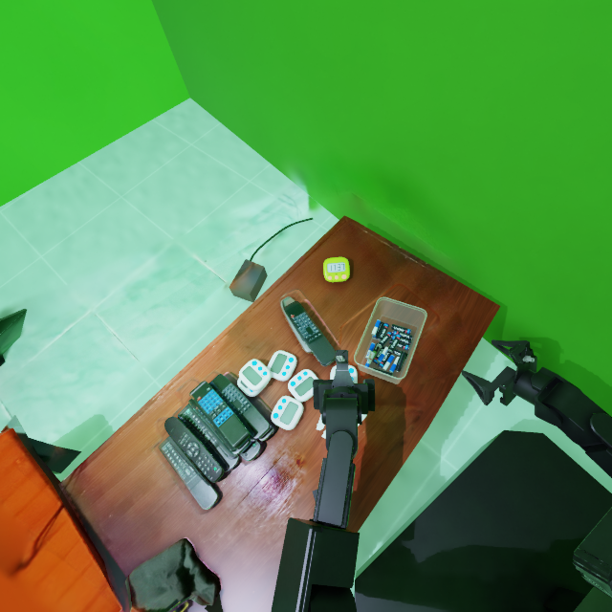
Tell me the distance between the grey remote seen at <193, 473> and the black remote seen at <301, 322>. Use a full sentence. The straight-line distance between the grey remote seen at <193, 473> and the black remote seen at <301, 322> is 43.8 cm.
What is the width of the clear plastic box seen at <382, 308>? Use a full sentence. For the clear plastic box seen at <382, 308>, the width is 13.0 cm.
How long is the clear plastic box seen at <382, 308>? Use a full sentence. The estimate for the length of the clear plastic box seen at <382, 308> is 19.9 cm.
